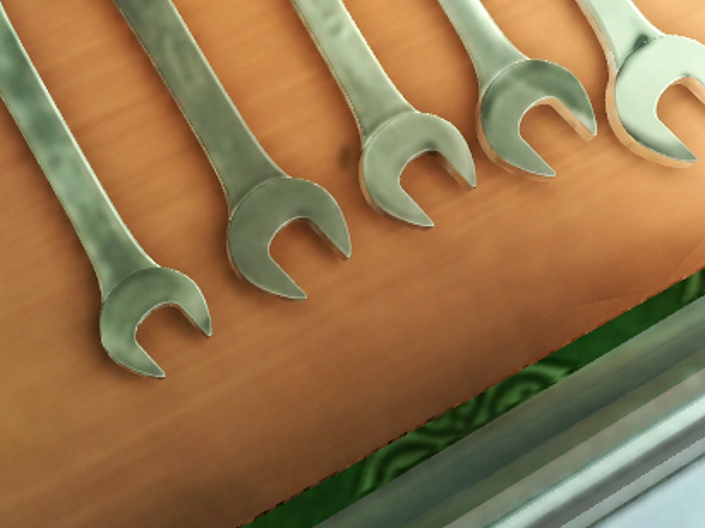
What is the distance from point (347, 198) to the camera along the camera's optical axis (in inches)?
15.26

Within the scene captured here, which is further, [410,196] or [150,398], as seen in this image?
[410,196]

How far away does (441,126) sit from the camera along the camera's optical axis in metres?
0.391

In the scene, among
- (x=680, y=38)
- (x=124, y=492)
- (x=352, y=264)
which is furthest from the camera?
(x=680, y=38)

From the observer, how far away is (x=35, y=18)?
1.243ft

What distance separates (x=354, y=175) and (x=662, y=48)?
0.343 feet

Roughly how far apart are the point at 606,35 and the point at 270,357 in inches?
5.64

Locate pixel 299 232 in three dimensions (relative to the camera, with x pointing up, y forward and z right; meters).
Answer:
(0.009, 0.383, -0.015)

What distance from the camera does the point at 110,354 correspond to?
359 millimetres

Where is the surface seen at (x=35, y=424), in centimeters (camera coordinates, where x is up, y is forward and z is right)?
(-4.3, 35.7, -8.6)

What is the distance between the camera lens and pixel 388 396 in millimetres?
378

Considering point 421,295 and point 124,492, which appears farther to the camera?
point 421,295

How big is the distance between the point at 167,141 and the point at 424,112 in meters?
0.077

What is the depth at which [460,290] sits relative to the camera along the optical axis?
389 mm

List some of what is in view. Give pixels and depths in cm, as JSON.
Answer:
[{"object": "dark open end wrench", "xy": [249, 199], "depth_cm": 37.5}]

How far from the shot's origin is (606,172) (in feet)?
1.332

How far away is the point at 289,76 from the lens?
1.283 feet
